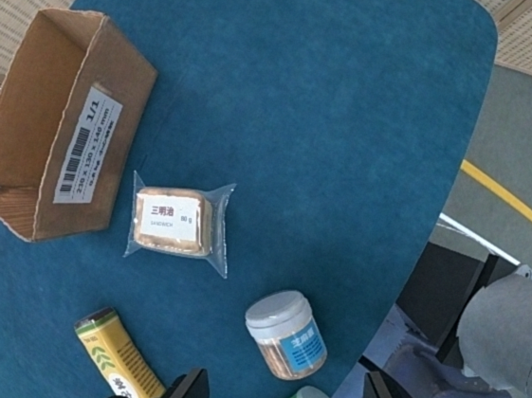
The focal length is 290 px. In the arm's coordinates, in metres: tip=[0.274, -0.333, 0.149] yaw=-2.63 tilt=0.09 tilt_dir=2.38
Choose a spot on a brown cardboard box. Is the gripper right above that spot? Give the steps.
Brown cardboard box: at (82, 90)
Where the gripper would land: (291, 278)
Error right in the image ≈ -0.201 m
Error up in the image ≈ 0.202 m
Image right, in the arm's axes = (cos(yaw), sin(yaw)) = (cos(-2.63), sin(-2.63)) = (-0.872, -0.490)
Image up, in the arm's axes = (-sin(yaw), cos(yaw)) = (0.490, -0.872)
Move = error right · image right + error up · image up = -0.201 · (-0.872, -0.490) + 0.202 · (0.490, -0.872) = (0.274, -0.078) m
Target = tip + move = (0.274, -0.333) + (0.274, -0.078) = (0.548, -0.411) m
Distance to move = √(0.274² + (-0.078)²) = 0.285 m
Lined up (within 0.02 m)? 0.285 ≥ 0.02, so no
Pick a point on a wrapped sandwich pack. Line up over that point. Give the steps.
Wrapped sandwich pack: at (201, 221)
Where the gripper would land: (291, 278)
Error right in the image ≈ -0.091 m
Error up in the image ≈ 0.076 m
Image right, in the arm's axes = (cos(yaw), sin(yaw)) = (cos(-2.63), sin(-2.63)) = (-0.872, -0.490)
Image up, in the arm's axes = (-sin(yaw), cos(yaw)) = (0.490, -0.872)
Move = error right · image right + error up · image up = -0.091 · (-0.872, -0.490) + 0.076 · (0.490, -0.872) = (0.117, -0.022) m
Target = tip + move = (0.274, -0.333) + (0.117, -0.022) = (0.391, -0.355) m
Distance to move = √(0.117² + (-0.022)²) = 0.119 m
Lined up before the move (within 0.02 m)? 0.119 ≥ 0.02, so no
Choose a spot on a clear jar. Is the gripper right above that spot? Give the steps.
Clear jar: at (307, 349)
Where the gripper would land: (291, 278)
Error right in the image ≈ 0.018 m
Error up in the image ≈ -0.063 m
Image right, in the arm's axes = (cos(yaw), sin(yaw)) = (cos(-2.63), sin(-2.63)) = (-0.872, -0.490)
Image up, in the arm's axes = (-sin(yaw), cos(yaw)) = (0.490, -0.872)
Move = error right · image right + error up · image up = 0.018 · (-0.872, -0.490) + (-0.063) · (0.490, -0.872) = (-0.047, 0.046) m
Target = tip + move = (0.274, -0.333) + (-0.047, 0.046) = (0.227, -0.287) m
Distance to move = √((-0.047)² + 0.046²) = 0.066 m
Lined up (within 0.02 m)? 0.066 ≥ 0.02, so no
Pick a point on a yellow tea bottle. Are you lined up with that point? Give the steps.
Yellow tea bottle: at (118, 346)
Where the gripper would land: (291, 278)
Error right in the image ≈ -0.235 m
Error up in the image ≈ -0.103 m
Image right, in the arm's axes = (cos(yaw), sin(yaw)) = (cos(-2.63), sin(-2.63)) = (-0.872, -0.490)
Image up, in the arm's axes = (-sin(yaw), cos(yaw)) = (0.490, -0.872)
Move = error right · image right + error up · image up = -0.235 · (-0.872, -0.490) + (-0.103) · (0.490, -0.872) = (0.154, 0.205) m
Target = tip + move = (0.274, -0.333) + (0.154, 0.205) = (0.428, -0.128) m
Distance to move = √(0.154² + 0.205²) = 0.256 m
Lined up (within 0.02 m)? 0.256 ≥ 0.02, so no
